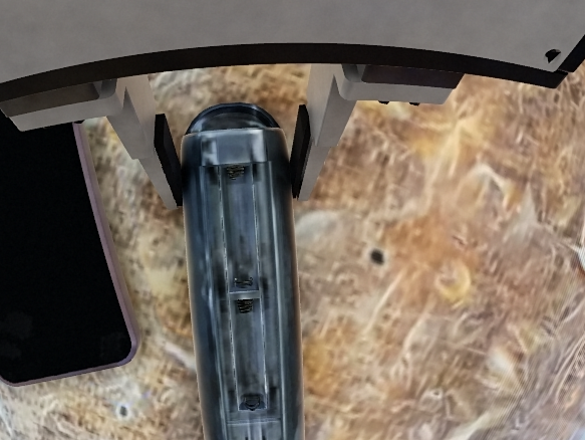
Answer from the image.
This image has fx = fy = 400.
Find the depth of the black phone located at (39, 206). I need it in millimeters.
143 mm
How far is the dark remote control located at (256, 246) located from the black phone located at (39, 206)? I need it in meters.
0.092 m
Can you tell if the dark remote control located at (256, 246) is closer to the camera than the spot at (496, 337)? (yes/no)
yes
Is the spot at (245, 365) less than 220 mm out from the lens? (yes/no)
yes
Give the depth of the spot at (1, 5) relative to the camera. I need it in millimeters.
45 mm
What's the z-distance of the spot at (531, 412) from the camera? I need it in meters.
0.196 m
